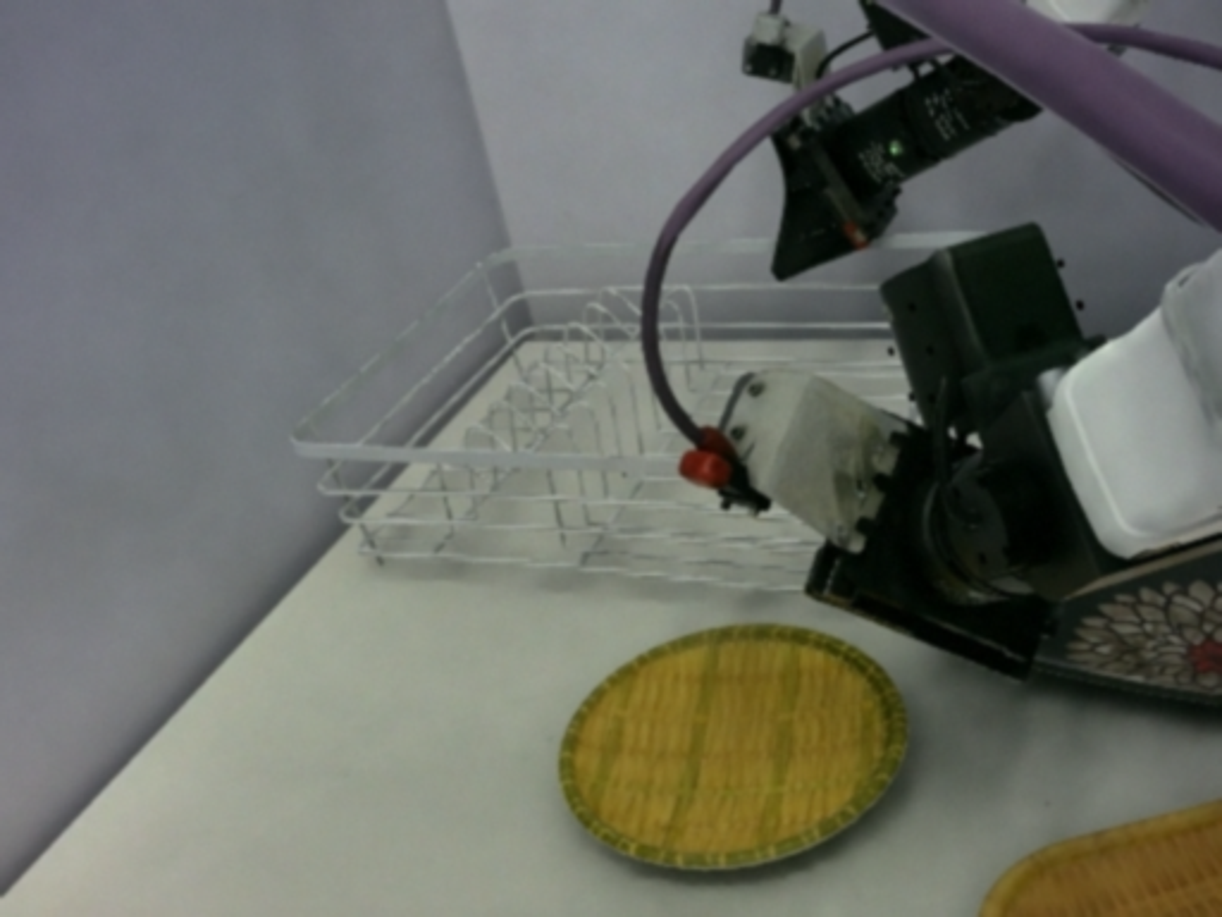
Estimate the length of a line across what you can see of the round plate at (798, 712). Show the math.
Real span ≈ 17.9 cm
Opposite edges: (561, 746), (906, 746)
Span in the image = 906 - 561 = 345 px
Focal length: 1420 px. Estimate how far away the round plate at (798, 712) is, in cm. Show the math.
Distance from the camera = focal length * real span / span in the image = 1420 * 17.9 / 345 = 73.7 cm
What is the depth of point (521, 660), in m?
0.864
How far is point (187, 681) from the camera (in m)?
0.921
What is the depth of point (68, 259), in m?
0.824
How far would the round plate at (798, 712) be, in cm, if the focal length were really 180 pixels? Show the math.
Distance from the camera = focal length * real span / span in the image = 180 * 17.9 / 345 = 9.3 cm
